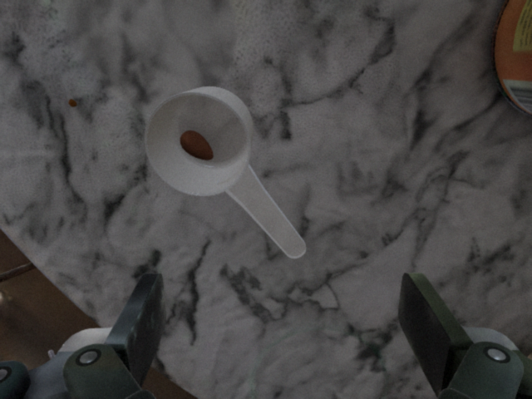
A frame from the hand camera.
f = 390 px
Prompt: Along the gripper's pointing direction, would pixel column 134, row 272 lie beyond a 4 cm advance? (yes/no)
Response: yes

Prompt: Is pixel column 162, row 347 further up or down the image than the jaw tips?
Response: In the image, pixel column 162, row 347 appears further down.

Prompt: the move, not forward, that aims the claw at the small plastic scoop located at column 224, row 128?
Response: 3.0 cm left and 4.3 cm up, then it's aligned.

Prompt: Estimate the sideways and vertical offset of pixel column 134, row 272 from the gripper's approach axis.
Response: The alignment correction needed for pixel column 134, row 272 in the gripper's own frame is 9.0 cm left and 4.8 cm down.

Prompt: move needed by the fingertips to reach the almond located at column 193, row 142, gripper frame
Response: 4.6 cm left, 3.7 cm up and 7.3 cm forward in the hand's frame.

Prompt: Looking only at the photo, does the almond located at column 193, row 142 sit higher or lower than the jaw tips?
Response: The almond located at column 193, row 142 is higher in the photo.

